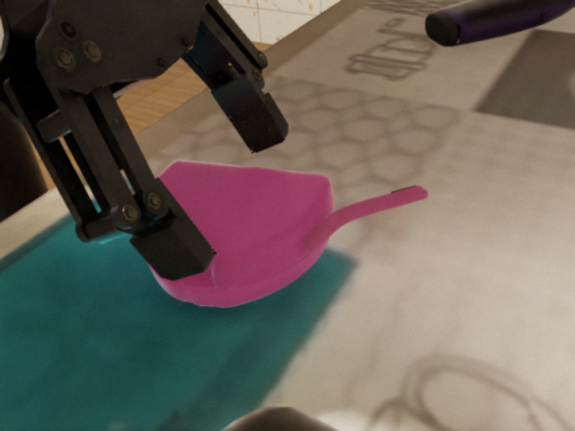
**Question:** Can you tell me which is farther away, the point at (x=315, y=242) or the point at (x=275, y=129)?
**Answer:** the point at (x=275, y=129)

**Question:** Can you tell me which is farther away, the point at (x=205, y=56) or the point at (x=58, y=182)?
**Answer:** the point at (x=205, y=56)

**Question:** Can you tell me which is farther away, the point at (x=84, y=13) or the point at (x=317, y=178)?
**Answer:** the point at (x=317, y=178)

**Question:** What distance is the point at (x=252, y=206) from the camera at?
**Answer:** 20.8 cm

**Question:** what's the real distance the point at (x=315, y=242) to the point at (x=252, y=206)
**Answer:** 2.7 cm

